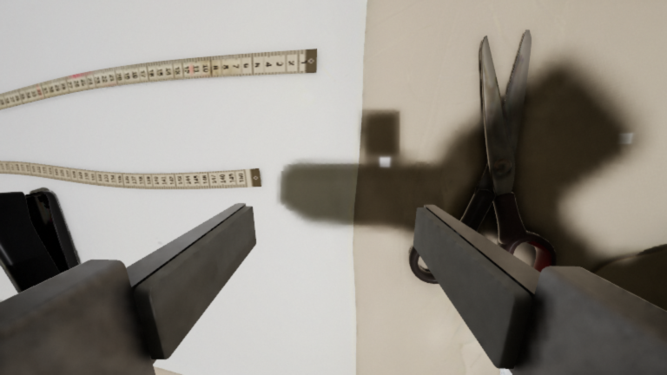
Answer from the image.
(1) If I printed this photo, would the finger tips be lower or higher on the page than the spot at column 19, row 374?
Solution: The finger tips are higher in the photo.
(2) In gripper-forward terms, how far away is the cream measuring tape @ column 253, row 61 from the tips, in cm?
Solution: It's 10.7 centimetres.
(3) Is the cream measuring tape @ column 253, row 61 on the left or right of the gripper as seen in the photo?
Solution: left
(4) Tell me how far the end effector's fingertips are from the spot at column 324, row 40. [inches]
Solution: Around 5.8 inches, I'd say.
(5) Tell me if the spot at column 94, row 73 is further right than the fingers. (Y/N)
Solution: N
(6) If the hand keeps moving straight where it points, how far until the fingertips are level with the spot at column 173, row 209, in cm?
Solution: 12.1 centimetres or so.
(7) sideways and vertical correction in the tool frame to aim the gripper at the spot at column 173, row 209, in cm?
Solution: Move the gripper 17.2 centimetres to the left and 3.9 centimetres down.
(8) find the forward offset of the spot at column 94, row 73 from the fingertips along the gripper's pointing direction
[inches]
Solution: Close to 5.6 inches.
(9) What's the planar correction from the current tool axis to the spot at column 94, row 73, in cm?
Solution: To center the spot at column 94, row 73 on the tool axis, the gripper moves 24.4 centimetres to the left and 9.8 centimetres up.
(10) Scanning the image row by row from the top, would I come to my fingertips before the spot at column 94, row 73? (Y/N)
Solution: N.
